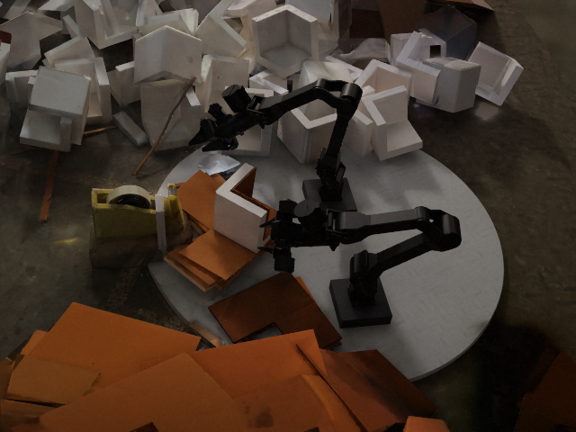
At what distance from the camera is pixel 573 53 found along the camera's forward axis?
10.536 feet

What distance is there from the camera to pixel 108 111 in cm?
260.3

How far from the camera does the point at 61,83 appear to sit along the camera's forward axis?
2.42 m

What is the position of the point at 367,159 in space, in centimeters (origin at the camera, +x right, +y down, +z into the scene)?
(26.2, -18.5, 259.7)

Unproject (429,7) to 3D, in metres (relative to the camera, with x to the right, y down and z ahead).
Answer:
(0.568, -0.835, 3.161)

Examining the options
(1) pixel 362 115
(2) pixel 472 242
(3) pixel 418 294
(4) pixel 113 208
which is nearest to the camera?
(4) pixel 113 208

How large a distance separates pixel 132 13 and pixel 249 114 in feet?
2.44

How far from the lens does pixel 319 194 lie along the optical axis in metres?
2.39

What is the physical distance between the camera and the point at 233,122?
2.27 metres

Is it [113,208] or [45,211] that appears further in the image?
[45,211]

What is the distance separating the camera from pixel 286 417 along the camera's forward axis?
158.7 cm

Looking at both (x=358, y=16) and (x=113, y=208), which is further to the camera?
(x=358, y=16)

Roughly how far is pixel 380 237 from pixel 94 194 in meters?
0.84

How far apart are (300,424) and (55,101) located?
1.32 meters

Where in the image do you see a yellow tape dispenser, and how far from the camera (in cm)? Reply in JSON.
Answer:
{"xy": [141, 235], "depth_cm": 216.0}

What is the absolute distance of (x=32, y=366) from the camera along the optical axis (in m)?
1.74

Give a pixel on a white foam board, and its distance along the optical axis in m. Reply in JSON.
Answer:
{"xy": [243, 220], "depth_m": 2.157}

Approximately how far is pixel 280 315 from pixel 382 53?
1.17 m

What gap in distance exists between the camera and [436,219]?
1.96 meters
